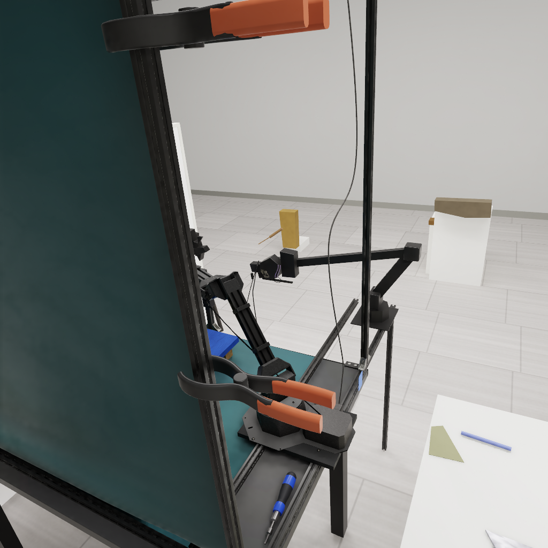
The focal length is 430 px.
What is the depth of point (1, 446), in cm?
110.2
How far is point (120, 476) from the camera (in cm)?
83.8
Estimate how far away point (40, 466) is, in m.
1.036
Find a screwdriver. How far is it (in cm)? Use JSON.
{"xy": [288, 488], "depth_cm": 98.4}
